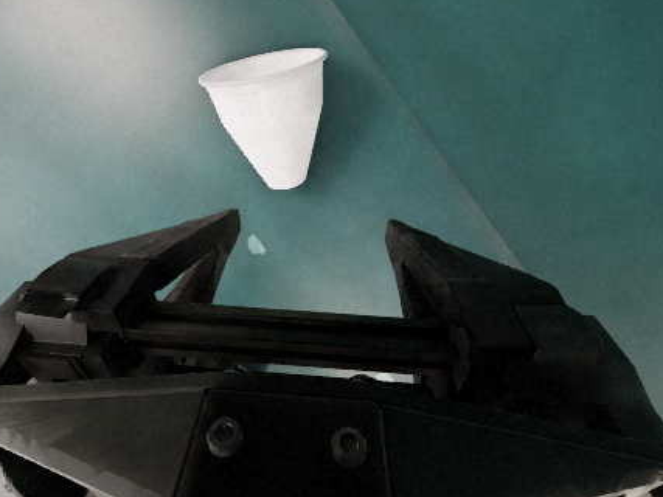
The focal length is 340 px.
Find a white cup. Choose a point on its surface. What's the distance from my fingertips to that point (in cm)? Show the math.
Where the fingertips would meet: at (311, 219), depth ~ 16.0 cm
White cup: at (283, 123), depth ~ 20.0 cm
Forward = object depth - fingertip depth = 20.0 - 16.0 = 4.0 cm
Right of the fingertips ~ -1.5 cm
Down from the fingertips ~ -6.1 cm
Total distance = sqrt(forward**2 + right**2 + down**2) = sqrt(4.0**2 + (-1.5)**2 + (-6.1)**2) = 7.4 cm
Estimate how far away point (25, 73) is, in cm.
26.8
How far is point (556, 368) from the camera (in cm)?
6.9
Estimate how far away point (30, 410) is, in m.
0.060
